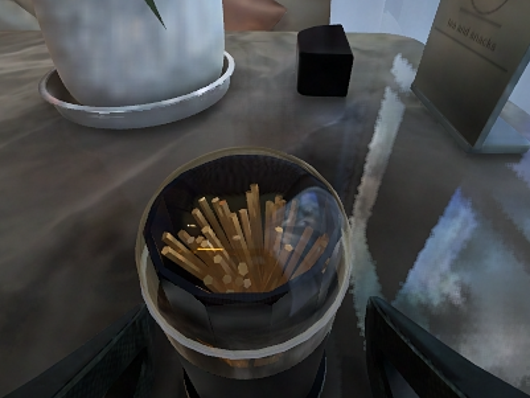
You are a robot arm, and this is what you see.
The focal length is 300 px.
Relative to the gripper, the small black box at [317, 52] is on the right.
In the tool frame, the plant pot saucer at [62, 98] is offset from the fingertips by 163 millimetres left, 48 millimetres up and 189 millimetres forward.
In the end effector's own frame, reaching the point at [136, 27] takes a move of 75 millimetres left, 96 millimetres up and 137 millimetres forward.
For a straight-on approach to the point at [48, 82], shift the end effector 168 millimetres left and 61 millimetres up.
